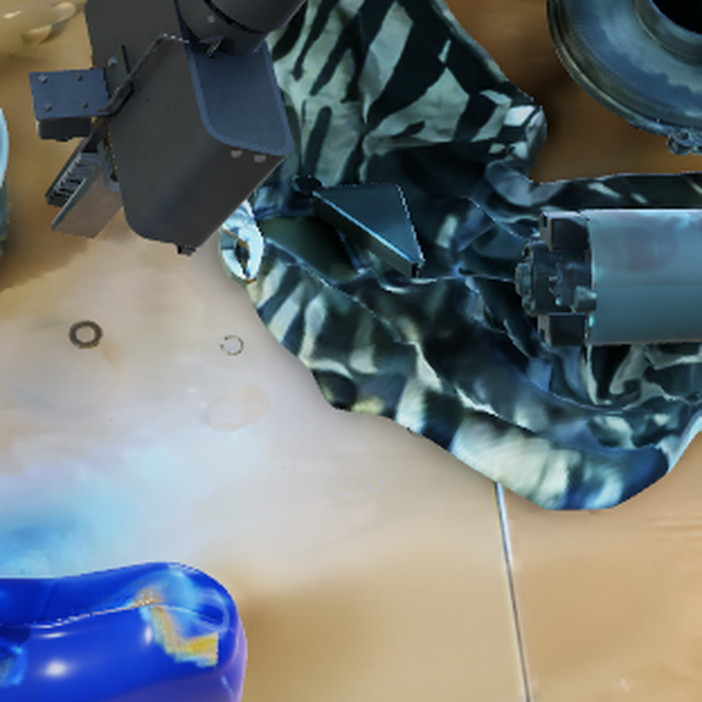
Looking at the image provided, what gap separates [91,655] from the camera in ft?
1.81

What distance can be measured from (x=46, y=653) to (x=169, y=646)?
44 millimetres

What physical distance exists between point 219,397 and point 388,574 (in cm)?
12.2

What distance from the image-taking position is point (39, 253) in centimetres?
86.5

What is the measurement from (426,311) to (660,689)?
216 mm

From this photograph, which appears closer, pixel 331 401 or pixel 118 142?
pixel 118 142

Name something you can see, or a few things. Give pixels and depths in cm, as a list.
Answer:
- blue oil bottle [109, 687]: 55.1 cm
- grey motor [617, 302]: 81.1 cm
- dark triangular bracket [356, 210]: 86.8 cm

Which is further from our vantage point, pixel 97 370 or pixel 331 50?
pixel 331 50

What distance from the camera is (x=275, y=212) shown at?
88.5 cm

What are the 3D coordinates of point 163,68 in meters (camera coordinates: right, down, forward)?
(-0.082, -0.123, 0.746)

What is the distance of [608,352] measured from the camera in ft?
2.83

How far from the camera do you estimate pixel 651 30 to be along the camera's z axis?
89.4cm

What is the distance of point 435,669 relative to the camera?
0.77 metres

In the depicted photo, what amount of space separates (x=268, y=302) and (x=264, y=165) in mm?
138

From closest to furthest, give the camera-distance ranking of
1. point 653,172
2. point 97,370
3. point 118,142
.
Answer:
point 118,142, point 97,370, point 653,172

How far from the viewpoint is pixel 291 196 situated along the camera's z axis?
89.5 centimetres

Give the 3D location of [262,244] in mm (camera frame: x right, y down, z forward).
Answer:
(-45, -55, 873)

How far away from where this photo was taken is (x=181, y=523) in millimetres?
796
